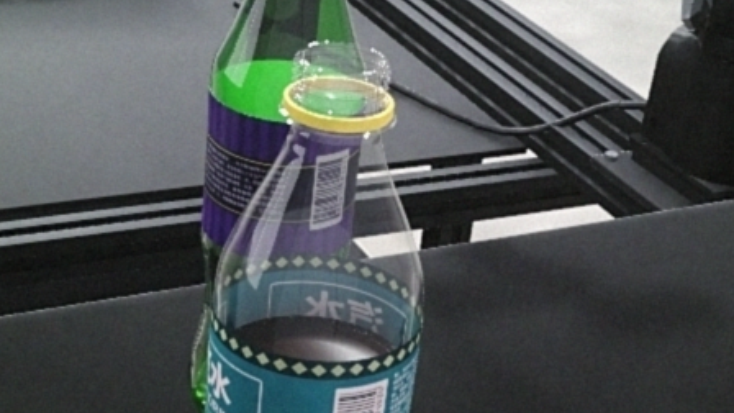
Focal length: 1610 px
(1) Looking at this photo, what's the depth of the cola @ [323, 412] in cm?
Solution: 45.4
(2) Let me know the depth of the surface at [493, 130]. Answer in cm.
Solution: 117.1
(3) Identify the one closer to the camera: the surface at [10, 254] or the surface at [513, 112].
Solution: surface at [10, 254]
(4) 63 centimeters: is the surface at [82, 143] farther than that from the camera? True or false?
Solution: true
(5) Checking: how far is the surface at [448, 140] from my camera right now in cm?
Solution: 116.3
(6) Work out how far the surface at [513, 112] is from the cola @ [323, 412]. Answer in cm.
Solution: 76.6
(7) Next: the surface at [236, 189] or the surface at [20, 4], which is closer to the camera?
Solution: surface at [236, 189]
